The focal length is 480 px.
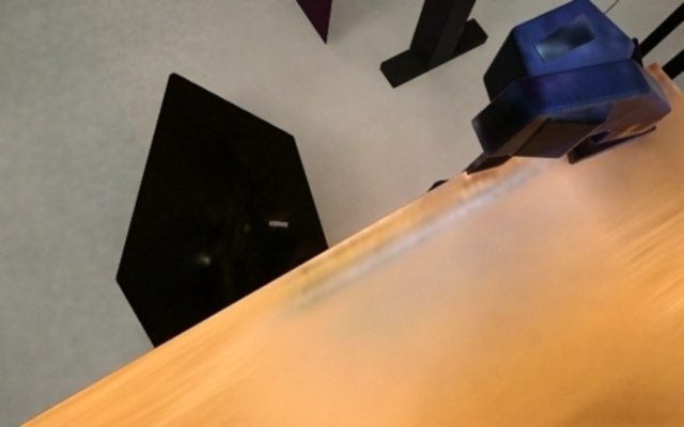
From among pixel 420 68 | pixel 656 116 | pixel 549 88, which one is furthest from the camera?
pixel 420 68

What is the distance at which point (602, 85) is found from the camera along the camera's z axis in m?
0.181

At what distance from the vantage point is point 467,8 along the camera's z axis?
2.975 ft

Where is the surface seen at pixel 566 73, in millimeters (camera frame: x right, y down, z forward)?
(86, -54, 182)

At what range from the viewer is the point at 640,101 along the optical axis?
191mm

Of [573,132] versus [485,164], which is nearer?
[573,132]

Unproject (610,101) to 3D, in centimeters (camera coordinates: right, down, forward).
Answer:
(10.3, -4.3, 18.2)

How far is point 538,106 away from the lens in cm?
17.5

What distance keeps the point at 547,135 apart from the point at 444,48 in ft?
2.912

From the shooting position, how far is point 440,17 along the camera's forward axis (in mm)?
916

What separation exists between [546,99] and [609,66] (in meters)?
0.032

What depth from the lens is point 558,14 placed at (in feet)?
0.640

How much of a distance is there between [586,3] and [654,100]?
49mm

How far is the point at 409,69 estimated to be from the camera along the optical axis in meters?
1.055

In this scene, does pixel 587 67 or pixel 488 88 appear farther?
pixel 488 88

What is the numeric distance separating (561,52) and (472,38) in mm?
988

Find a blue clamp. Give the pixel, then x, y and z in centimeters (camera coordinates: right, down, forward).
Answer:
(597, 104), at (9.7, -4.1, 18.0)

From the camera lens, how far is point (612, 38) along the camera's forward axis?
0.193m
